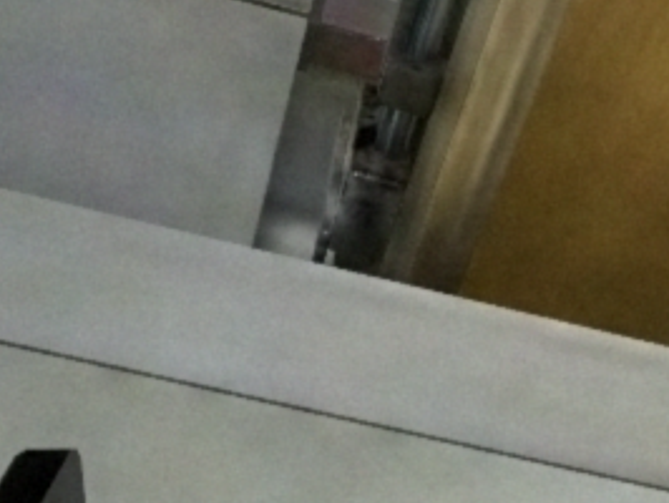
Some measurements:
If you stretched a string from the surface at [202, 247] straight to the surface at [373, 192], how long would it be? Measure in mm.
84 mm
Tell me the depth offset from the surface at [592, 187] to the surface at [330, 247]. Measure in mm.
-45 mm
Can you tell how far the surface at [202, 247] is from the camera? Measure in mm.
200 mm
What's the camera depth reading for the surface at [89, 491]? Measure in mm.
190 mm
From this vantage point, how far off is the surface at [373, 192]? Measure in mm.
276 mm
